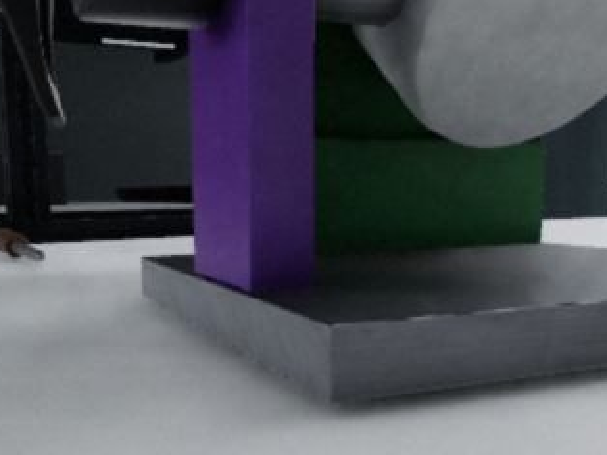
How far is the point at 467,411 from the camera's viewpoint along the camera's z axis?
106 mm

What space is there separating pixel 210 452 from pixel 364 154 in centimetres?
14.9

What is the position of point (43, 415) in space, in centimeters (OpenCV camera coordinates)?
(-3.9, 2.8, 10.2)

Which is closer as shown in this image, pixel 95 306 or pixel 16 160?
pixel 95 306

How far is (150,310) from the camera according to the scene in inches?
7.78

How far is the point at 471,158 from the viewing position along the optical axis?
242 mm

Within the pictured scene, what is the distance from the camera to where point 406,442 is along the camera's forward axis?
92 mm

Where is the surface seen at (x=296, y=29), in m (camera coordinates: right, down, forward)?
(-0.002, -0.037, 0.140)

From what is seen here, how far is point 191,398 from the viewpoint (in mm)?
112

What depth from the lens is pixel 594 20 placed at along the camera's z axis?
0.177 meters

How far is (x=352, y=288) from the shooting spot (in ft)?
0.466

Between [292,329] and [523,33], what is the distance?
0.319 feet

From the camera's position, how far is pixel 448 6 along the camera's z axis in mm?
160

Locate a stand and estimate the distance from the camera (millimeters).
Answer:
[319,171], 218 millimeters

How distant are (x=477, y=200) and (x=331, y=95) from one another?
0.066 metres

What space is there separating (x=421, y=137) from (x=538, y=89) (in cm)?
5.4
